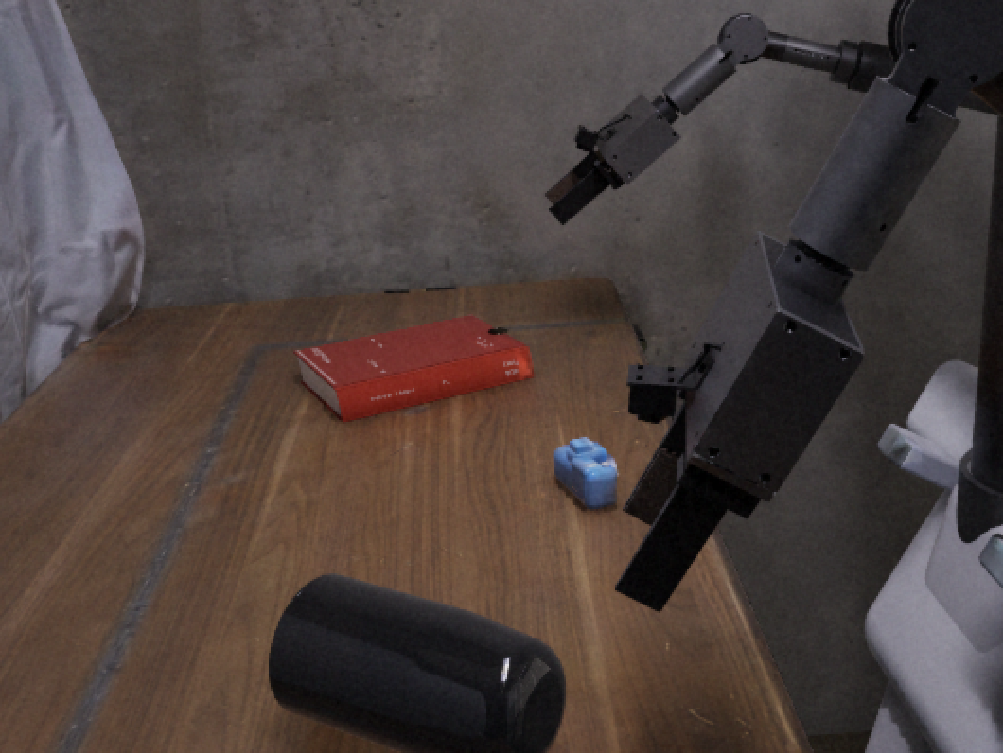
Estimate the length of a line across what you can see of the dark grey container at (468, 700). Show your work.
True size: about 18.9 cm
Edge pixels: (273, 635), (563, 718)
Size in pixels = sqrt((563 - 273)^2 + (718 - 635)^2) = 302 px
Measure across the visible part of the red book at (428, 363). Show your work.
True size: about 25.9 cm
Edge pixels: (306, 389), (524, 344)
Size in pixels = sqrt((524 - 306)^2 + (389 - 344)^2) = 223 px
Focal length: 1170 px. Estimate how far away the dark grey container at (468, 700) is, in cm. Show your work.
Depth = focal length * true size / size in pixels = 1170 * 18.9 / 302 = 73.2 cm
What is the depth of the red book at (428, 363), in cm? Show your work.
Depth = focal length * true size / size in pixels = 1170 * 25.9 / 223 = 135.9 cm
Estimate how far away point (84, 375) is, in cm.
147.7
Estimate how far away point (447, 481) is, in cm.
112.0
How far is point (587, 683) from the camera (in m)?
0.80
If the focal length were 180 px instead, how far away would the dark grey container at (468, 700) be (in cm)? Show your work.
Depth = focal length * true size / size in pixels = 180 * 18.9 / 302 = 11.3 cm
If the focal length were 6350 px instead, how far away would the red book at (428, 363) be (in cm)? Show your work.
Depth = focal length * true size / size in pixels = 6350 * 25.9 / 223 = 737.5 cm
